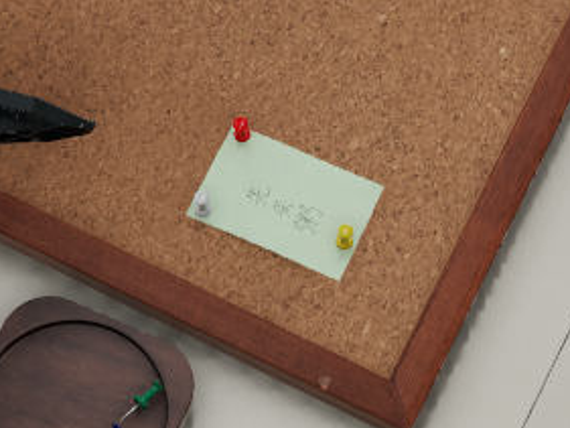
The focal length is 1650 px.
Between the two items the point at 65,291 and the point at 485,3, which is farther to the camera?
the point at 485,3

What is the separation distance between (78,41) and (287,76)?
0.329 ft

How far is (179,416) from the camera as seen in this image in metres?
0.710

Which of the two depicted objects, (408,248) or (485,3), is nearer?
(408,248)

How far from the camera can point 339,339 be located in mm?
727

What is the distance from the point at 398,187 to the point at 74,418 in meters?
0.181

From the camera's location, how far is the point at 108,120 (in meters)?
0.763

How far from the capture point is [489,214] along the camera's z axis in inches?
29.54

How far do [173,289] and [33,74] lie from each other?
0.127 m

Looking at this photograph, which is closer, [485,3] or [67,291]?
[67,291]

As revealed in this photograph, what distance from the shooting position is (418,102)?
0.774 m

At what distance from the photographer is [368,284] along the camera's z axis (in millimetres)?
737

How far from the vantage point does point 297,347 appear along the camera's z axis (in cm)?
72.2

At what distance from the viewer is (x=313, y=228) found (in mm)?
745

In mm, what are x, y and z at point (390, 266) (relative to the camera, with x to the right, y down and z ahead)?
(47, 24, 741)

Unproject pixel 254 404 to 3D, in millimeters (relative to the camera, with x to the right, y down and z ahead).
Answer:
(-13, 85, 729)

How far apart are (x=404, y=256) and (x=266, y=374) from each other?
8.2 centimetres

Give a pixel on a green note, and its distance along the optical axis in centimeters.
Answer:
(260, 171), 75.5 centimeters
